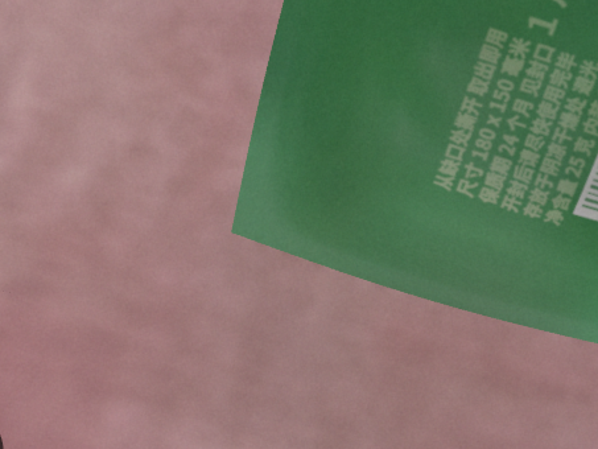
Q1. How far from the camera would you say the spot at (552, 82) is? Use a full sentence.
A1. The depth of the spot at (552, 82) is 18.2 cm.

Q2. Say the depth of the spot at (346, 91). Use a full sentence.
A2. The spot at (346, 91) appears at a camera distance of 18.8 cm.

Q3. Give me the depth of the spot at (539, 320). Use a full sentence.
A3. From where the picture was taken, the spot at (539, 320) is about 20.1 cm away.

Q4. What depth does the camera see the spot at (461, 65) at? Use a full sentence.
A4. In camera coordinates, the spot at (461, 65) has a depth of 18.3 cm.

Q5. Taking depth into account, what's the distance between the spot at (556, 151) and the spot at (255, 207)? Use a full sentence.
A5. A string stretched from the spot at (556, 151) to the spot at (255, 207) would measure 5.5 cm.

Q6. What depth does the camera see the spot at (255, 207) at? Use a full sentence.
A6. Measured from the camera, the spot at (255, 207) is 19.9 cm away.

